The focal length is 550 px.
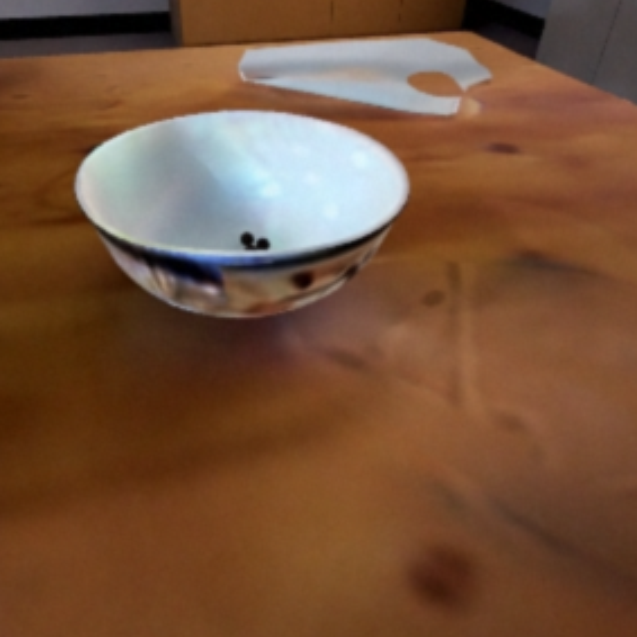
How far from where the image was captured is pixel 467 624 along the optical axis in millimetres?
128

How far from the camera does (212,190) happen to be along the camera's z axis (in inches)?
9.18

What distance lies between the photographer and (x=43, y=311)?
193 millimetres

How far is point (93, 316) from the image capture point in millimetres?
193

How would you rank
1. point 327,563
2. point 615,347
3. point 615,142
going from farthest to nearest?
1. point 615,142
2. point 615,347
3. point 327,563

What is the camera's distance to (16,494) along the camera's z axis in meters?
0.142

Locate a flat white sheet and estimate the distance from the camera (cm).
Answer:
[379, 64], 42.8 cm

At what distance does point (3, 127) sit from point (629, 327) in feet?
1.107

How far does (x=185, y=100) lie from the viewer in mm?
355

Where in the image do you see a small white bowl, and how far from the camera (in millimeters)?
[232,181], 236 millimeters

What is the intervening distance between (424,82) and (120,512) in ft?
1.205

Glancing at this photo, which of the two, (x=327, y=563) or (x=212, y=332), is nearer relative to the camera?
(x=327, y=563)

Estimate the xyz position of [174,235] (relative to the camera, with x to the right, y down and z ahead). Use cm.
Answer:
(-5.8, -3.4, 21.5)

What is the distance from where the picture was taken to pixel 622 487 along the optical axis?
15.7 cm

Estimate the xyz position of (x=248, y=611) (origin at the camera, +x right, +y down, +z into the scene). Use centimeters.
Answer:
(-1.6, 6.3, 12.6)

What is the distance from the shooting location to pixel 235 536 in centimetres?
13.8

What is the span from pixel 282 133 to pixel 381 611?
0.180 metres

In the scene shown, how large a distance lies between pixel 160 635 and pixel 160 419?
5.7cm

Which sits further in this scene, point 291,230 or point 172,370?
point 291,230
